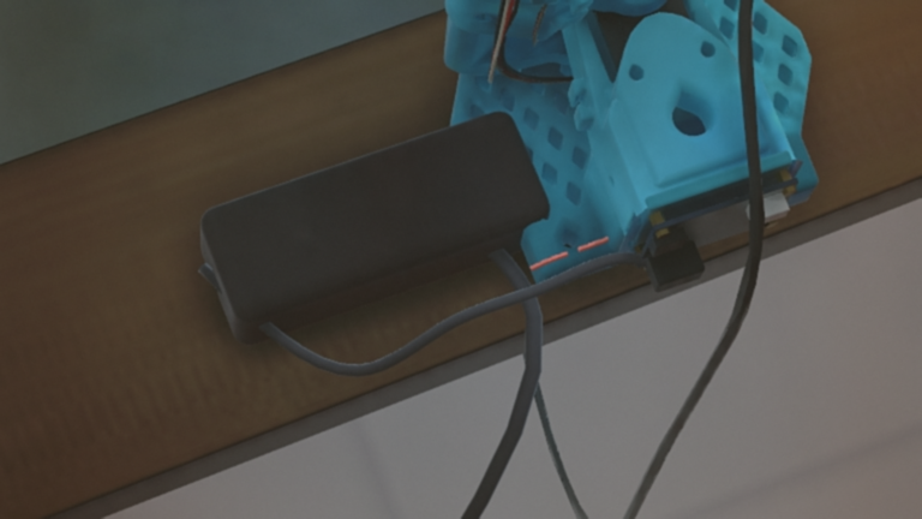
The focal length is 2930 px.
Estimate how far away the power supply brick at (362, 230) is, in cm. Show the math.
Actual size ≈ 9.6 cm
Edge pixels: (217, 281), (535, 170)
Size in the image = sqrt((535 - 217)^2 + (281 - 170)^2) = 337 px
Distance from the camera = focal length * actual size / size in the image = 2930 * 9.6 / 337 = 83.5 cm
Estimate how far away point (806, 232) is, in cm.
88.2
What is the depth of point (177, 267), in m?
0.85
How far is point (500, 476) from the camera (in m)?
0.87
